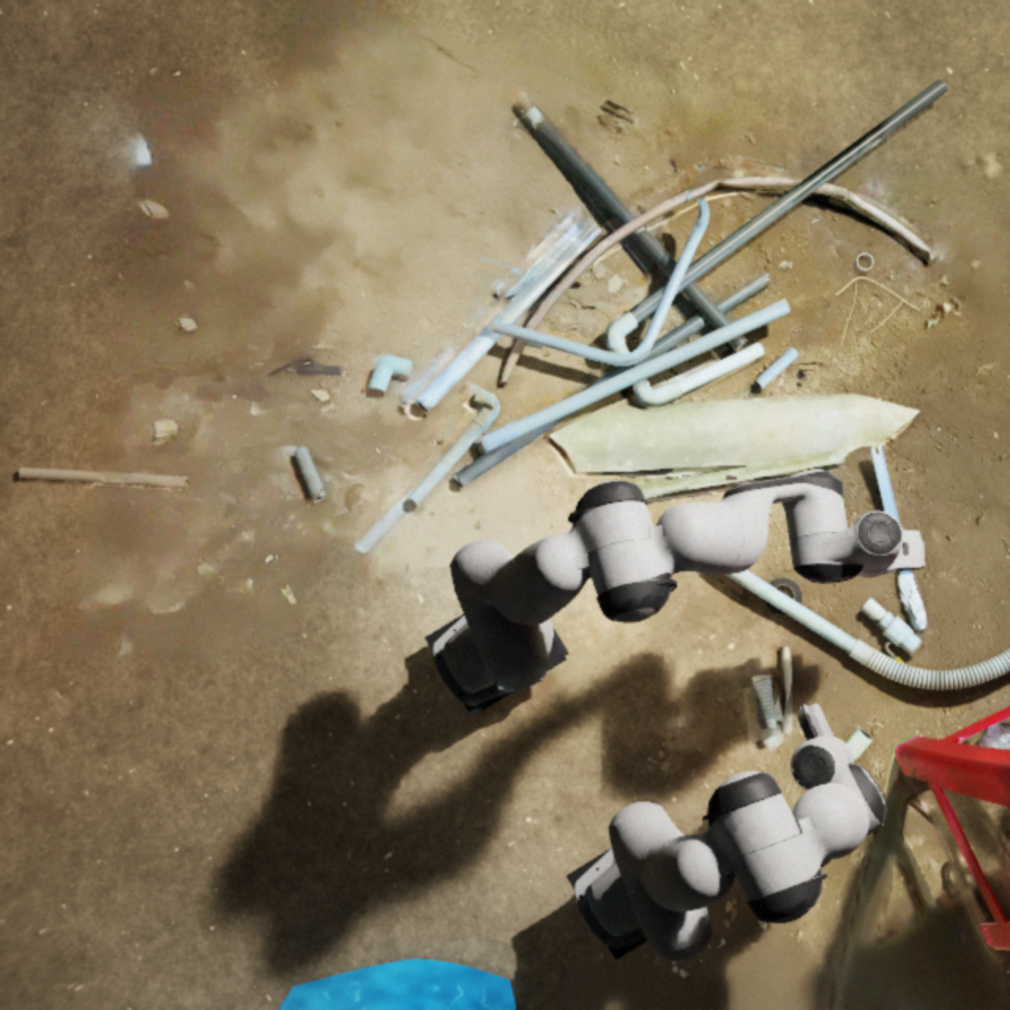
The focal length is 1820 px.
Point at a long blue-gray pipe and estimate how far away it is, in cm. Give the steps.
Location: (729, 332)
Endpoints: (481, 445), (788, 304)
Size in pixels = √((788 − 481)² + (445 − 304)²) = 338 px
True size ≈ 64.2 cm
Depth = focal length × true size / size in pixels = 1820 × 64.2 / 338 = 345.7 cm
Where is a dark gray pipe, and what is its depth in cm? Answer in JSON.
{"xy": [586, 177], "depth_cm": 350.7}
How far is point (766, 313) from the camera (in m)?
3.441
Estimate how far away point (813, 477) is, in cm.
293.1
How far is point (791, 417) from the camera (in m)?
3.462
